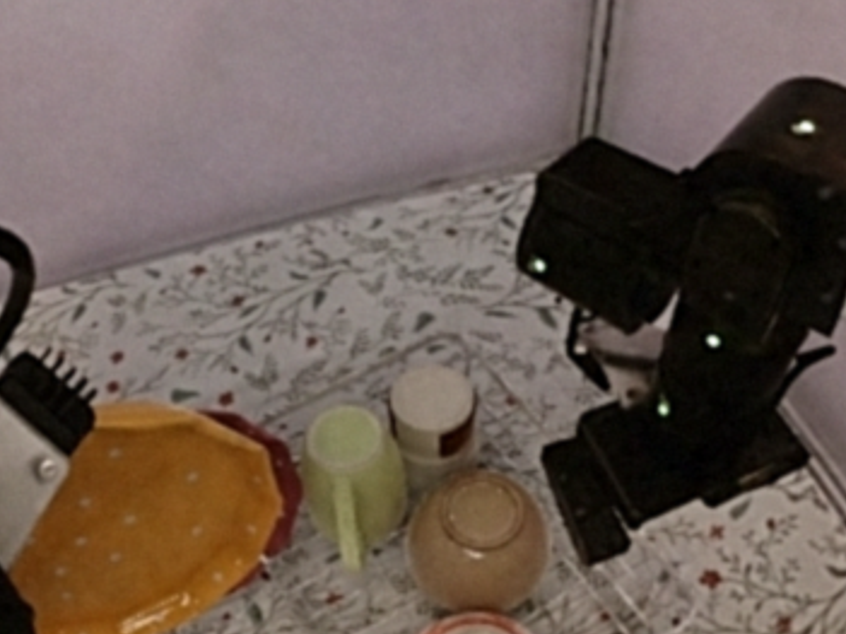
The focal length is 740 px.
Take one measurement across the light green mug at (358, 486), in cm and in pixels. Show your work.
Physical size ≈ 7.7 cm
Edges: (306, 500), (404, 475)
Size in pixels = √((404 - 306)² + (500 - 475)²) = 101 px
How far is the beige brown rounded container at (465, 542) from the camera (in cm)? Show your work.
Physical size ≈ 11.0 cm
Edges: (404, 542), (551, 542)
Size in pixels = 551 - 404 = 147 px
Depth = focal length · physical size / size in pixels = 740 · 11.0 / 147 = 55.4 cm
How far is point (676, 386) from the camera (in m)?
0.295
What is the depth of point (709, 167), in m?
0.220
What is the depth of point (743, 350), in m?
0.258
